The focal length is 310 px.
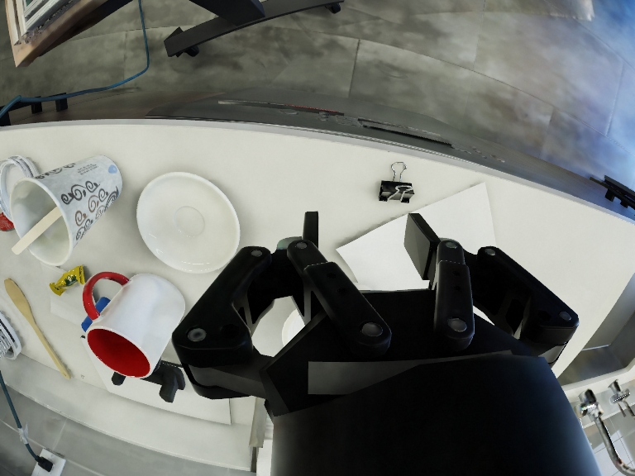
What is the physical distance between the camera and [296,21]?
2.906 ft

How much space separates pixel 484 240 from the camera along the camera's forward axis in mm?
331

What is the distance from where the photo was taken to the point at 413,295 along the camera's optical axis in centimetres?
10.1

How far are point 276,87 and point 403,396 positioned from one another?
1.134 meters

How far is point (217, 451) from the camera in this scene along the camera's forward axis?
1.617ft

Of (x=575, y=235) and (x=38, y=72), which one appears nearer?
(x=575, y=235)

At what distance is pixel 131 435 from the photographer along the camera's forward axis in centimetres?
46.6

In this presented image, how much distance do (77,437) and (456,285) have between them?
31.00 inches

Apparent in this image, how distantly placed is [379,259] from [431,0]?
107.3 centimetres

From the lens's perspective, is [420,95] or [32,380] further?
[420,95]

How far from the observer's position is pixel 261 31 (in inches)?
35.48

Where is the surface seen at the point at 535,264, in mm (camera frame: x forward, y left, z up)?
(353, -307, -37)

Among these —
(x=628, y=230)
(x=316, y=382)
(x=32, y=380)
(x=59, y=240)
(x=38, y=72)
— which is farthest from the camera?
(x=38, y=72)

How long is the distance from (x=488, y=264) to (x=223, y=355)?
0.110 meters

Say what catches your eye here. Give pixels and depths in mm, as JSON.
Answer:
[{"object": "small black clip", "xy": [402, 191], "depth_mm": 287}, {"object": "white paper cup", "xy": [68, 192], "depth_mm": 200}, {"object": "yellow packet", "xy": [64, 285], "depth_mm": 352}, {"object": "wooden utensil", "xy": [11, 284], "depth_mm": 376}, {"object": "white saucer", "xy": [204, 235], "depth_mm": 318}]

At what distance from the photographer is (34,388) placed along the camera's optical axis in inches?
17.85

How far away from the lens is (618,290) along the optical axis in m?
0.393

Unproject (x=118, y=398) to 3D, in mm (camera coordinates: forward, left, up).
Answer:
(531, 458, -371)
